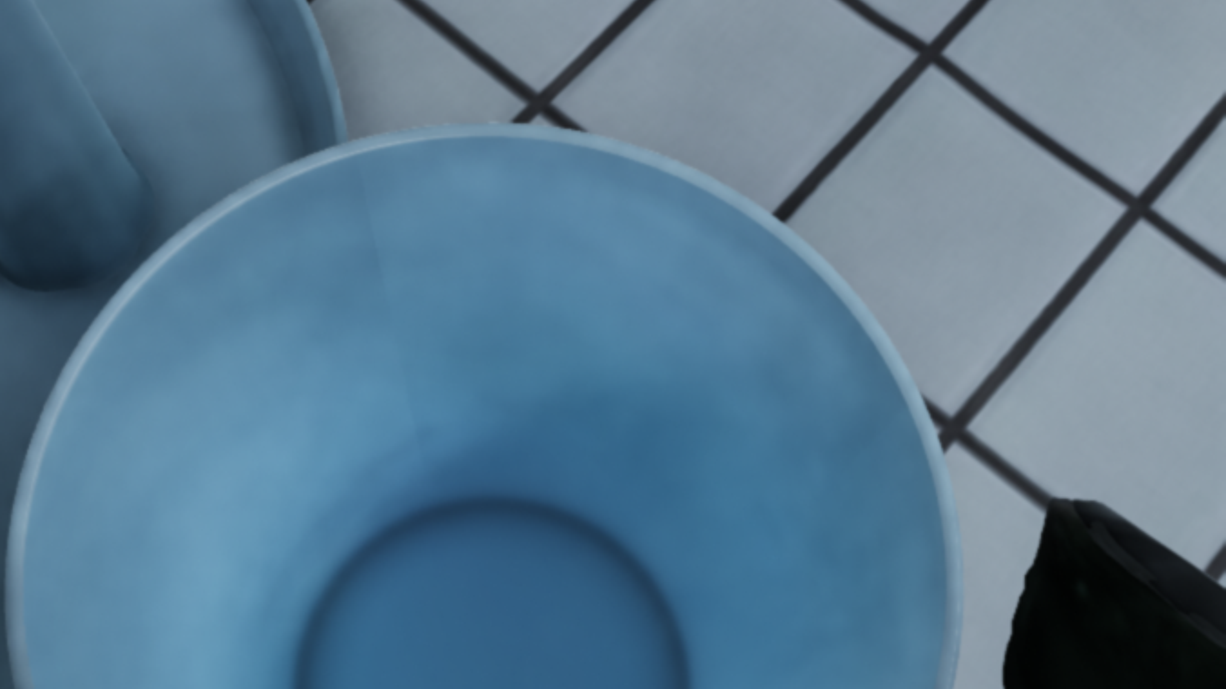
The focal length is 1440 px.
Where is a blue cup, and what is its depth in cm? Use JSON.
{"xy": [584, 544], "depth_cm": 19.5}
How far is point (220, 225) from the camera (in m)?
0.123
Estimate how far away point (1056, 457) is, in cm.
20.4
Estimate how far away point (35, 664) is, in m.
0.111
